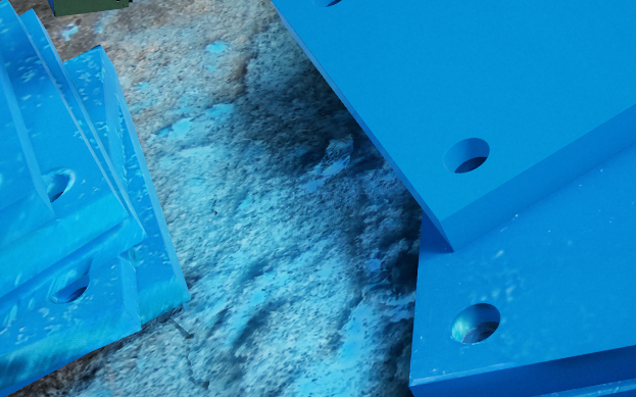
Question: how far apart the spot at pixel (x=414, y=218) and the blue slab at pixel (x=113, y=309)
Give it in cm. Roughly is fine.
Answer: 28 cm.

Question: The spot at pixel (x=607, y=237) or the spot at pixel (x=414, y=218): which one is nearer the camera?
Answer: The spot at pixel (x=607, y=237).

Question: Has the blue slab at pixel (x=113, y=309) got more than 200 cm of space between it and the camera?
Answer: No.

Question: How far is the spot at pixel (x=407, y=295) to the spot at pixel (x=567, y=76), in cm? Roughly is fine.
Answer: 23 cm.

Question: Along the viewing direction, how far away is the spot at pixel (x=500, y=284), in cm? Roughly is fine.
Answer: 126 cm.

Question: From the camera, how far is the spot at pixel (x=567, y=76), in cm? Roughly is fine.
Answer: 135 cm.

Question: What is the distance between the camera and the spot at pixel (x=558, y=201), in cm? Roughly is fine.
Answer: 130 cm.

